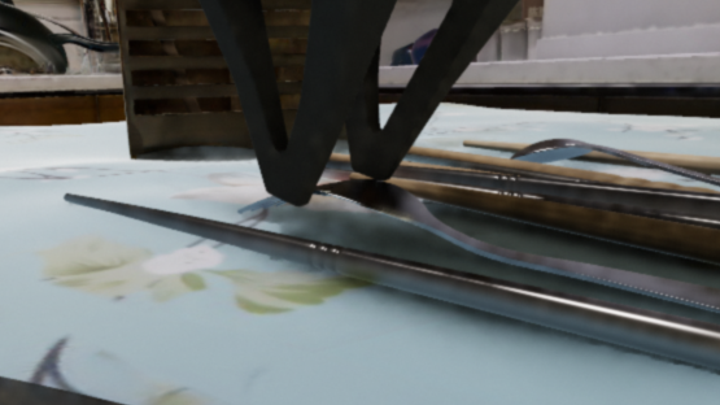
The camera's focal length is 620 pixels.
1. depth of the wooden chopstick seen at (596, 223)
approximately 16.6 centimeters
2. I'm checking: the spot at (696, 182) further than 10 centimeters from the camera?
yes
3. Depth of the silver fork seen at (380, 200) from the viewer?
approximately 16.5 centimeters
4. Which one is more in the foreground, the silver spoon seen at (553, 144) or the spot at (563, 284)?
the spot at (563, 284)
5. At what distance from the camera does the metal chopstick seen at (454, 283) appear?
approximately 11.8 centimeters
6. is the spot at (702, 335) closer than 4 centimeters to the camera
no
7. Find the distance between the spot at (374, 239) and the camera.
approximately 16.9 centimeters
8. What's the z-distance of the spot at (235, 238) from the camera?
approximately 15.7 centimeters
